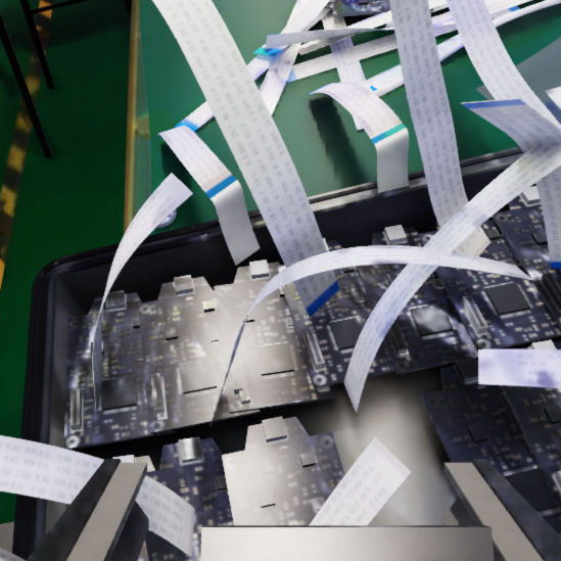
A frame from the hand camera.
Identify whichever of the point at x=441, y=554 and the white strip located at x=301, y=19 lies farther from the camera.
The white strip located at x=301, y=19 is the more distant one.
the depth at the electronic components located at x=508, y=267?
Roughly 206 millimetres from the viewpoint.
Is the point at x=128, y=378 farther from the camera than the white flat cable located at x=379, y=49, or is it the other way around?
The white flat cable located at x=379, y=49.
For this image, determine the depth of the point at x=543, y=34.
Maybe 384 millimetres.
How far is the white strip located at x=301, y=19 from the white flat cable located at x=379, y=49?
Just about 56 millimetres.
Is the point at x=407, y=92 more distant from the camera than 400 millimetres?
no
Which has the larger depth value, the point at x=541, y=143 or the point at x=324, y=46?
Looks like the point at x=324, y=46.
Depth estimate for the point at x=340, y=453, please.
The camera is 244 millimetres from the point at x=340, y=453.
